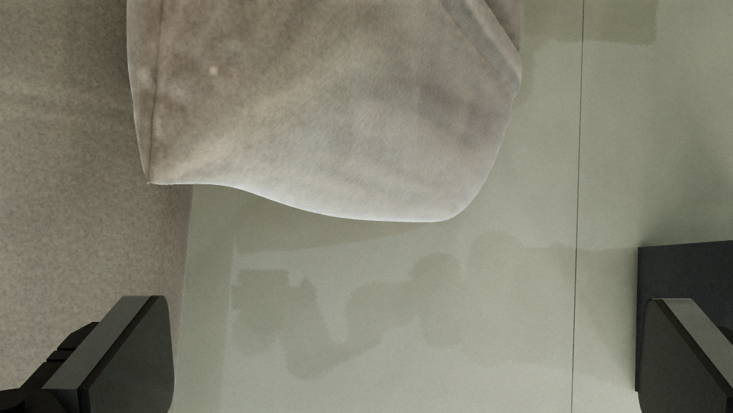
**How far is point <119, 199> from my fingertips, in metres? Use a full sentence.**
From the end effector fingertips to point <119, 199> it is 0.271 metres.

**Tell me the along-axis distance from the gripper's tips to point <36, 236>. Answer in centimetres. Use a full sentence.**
Moving straight along its axis, the tool tip reaches the level of point <36, 236> after 20.0 centimetres.

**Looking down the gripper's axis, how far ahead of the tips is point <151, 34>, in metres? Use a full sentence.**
Along the gripper's pointing direction, point <151, 34> lies ahead of the fingertips by 0.133 metres.

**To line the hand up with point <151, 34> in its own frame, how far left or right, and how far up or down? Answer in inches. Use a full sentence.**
The gripper should go 3.4 inches to the left and 1.8 inches up.

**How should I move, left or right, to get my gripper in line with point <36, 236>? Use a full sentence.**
With the gripper as reference, point <36, 236> sits to the left.

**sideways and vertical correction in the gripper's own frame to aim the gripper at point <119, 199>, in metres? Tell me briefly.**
It's 0.137 metres to the left and 0.040 metres down.

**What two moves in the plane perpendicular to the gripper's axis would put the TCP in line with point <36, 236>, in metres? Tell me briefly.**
You'd move 0.166 metres to the left and 0.050 metres down.

